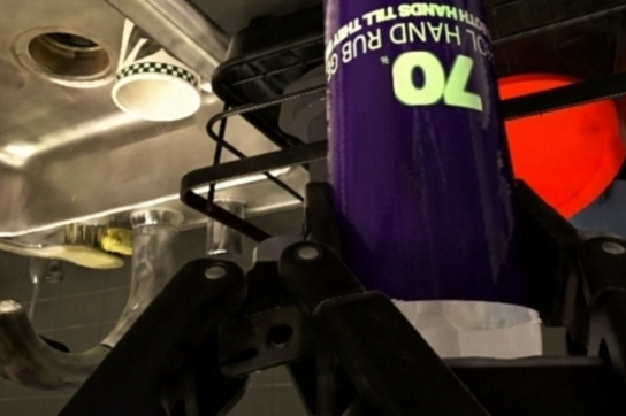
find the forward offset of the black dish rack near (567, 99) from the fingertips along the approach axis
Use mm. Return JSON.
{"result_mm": 80}
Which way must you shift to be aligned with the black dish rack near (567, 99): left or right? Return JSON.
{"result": "right"}
